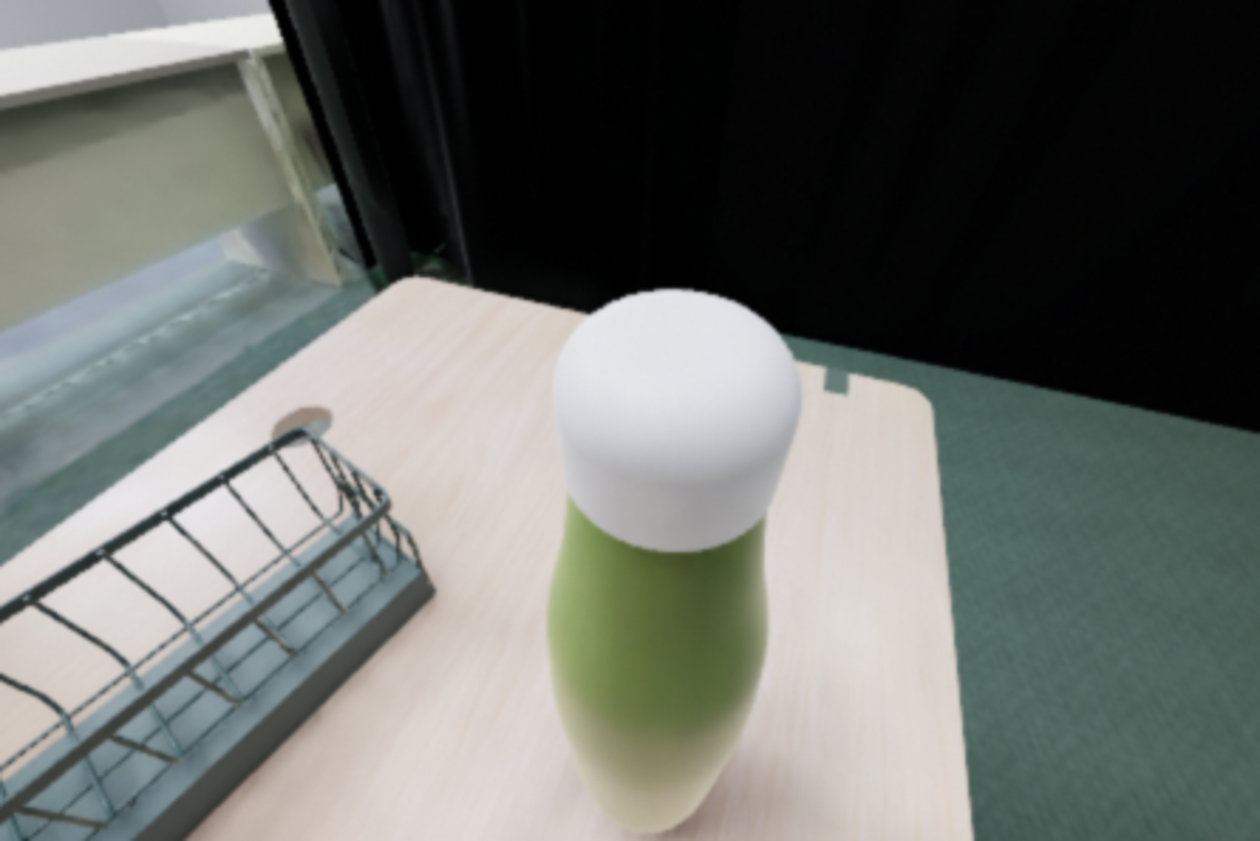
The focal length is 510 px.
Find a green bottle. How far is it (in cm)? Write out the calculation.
Position in the image: (641, 751)
Opposite edges: (549, 655), (760, 679)
Apparent span = √((760 - 549)² + (679 - 655)²) = 212 px
Actual span ≈ 5.5 cm
Distance = focal length · actual span / apparent span = 510 · 5.5 / 212 = 13.2 cm
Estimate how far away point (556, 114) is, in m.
1.332
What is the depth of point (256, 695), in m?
0.268
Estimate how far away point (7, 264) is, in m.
1.135
